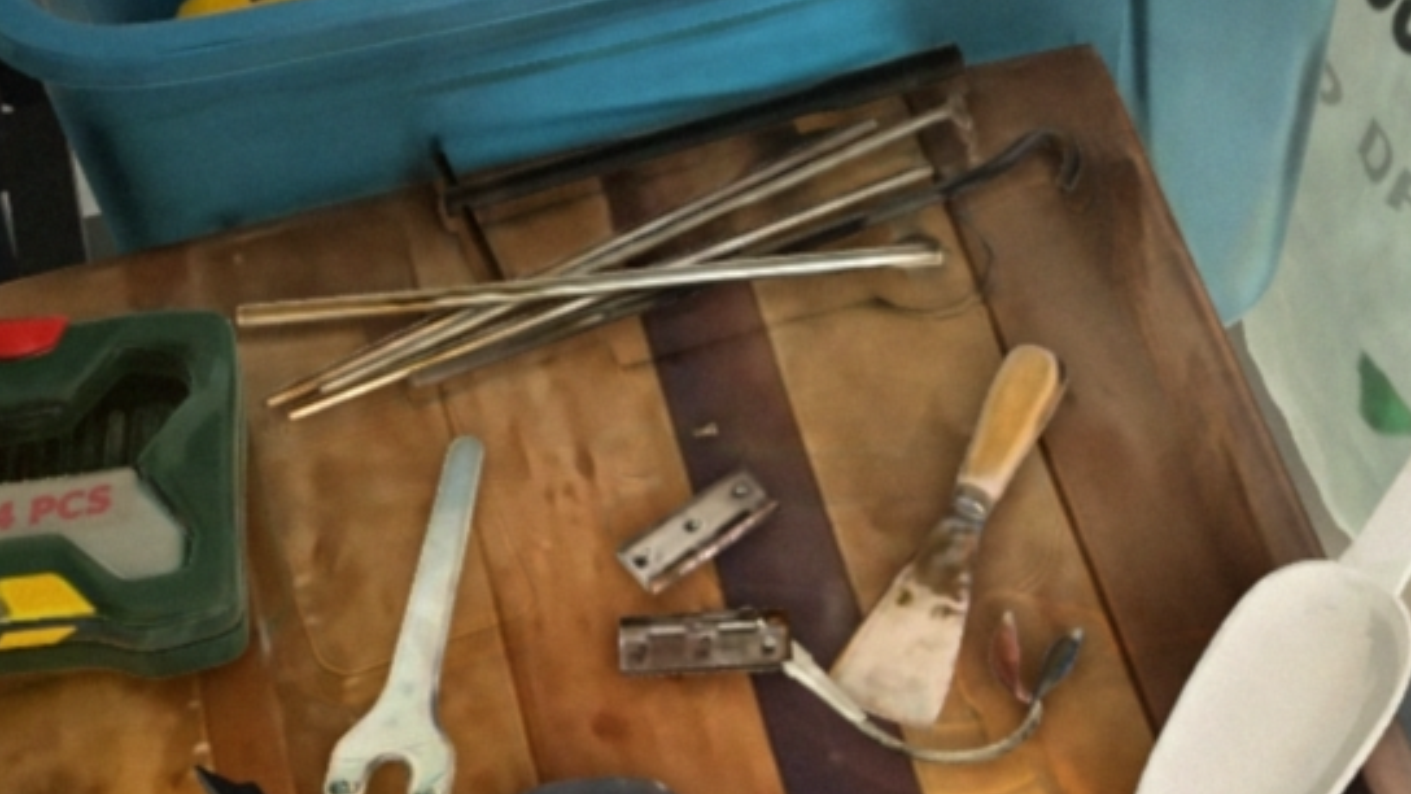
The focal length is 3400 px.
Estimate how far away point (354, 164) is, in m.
1.448
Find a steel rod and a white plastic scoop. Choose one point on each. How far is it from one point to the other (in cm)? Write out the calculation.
Steel rod: pixel (535, 294), depth ≈ 140.0 cm
White plastic scoop: pixel (1295, 709), depth ≈ 128.7 cm
Difference in the image plane ≈ 33.3 cm
Depth difference = 140.0 - 128.7 = 11.3 cm
Distance = √(difference in the image plane² + depth difference²) = √(33.3² + 11.3²) = 35.2 cm
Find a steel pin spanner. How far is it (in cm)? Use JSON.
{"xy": [416, 694], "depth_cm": 128.4}
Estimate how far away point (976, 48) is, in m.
1.530
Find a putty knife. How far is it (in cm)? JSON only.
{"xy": [888, 665], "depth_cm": 129.6}
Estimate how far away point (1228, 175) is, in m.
1.642
